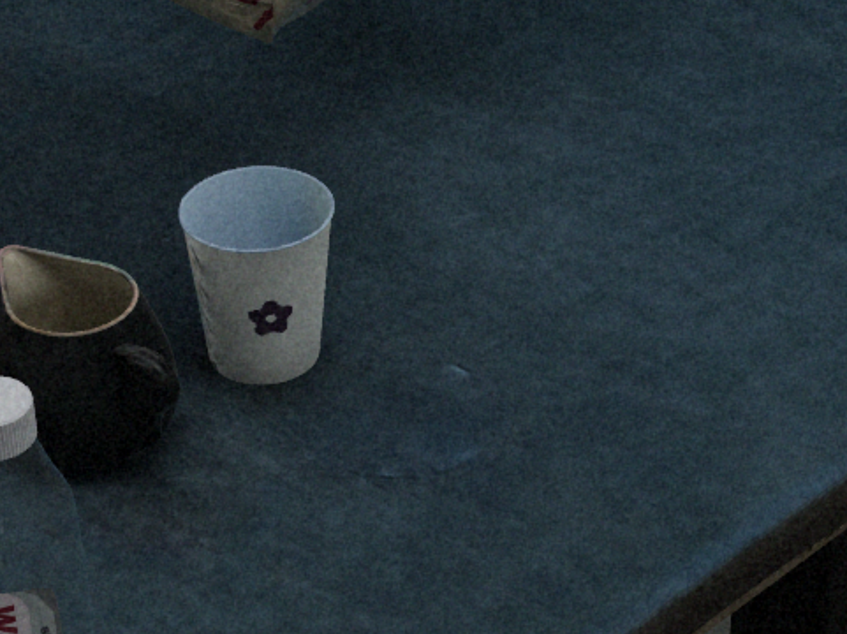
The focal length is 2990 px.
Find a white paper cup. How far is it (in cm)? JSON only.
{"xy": [257, 261], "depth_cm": 135.6}
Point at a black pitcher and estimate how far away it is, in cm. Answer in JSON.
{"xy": [104, 346], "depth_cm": 133.1}
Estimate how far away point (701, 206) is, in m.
1.49
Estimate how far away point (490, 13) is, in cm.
166.3
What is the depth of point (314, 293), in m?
1.39
